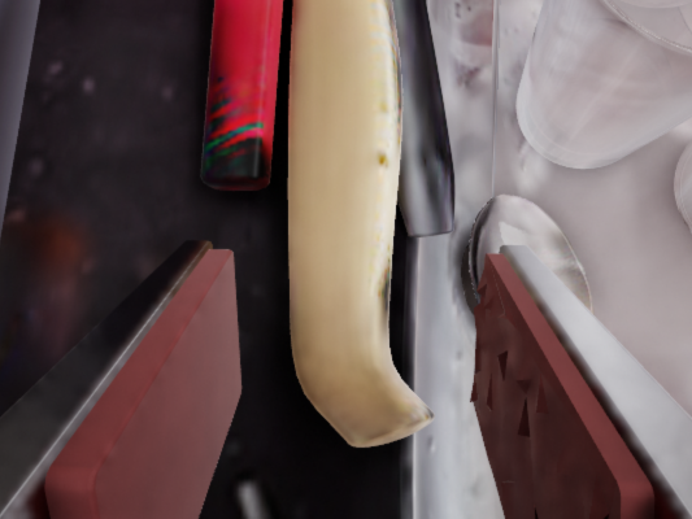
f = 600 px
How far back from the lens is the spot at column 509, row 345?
6.1 centimeters
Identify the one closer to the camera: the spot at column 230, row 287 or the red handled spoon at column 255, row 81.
the spot at column 230, row 287
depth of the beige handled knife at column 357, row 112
9.4 centimeters
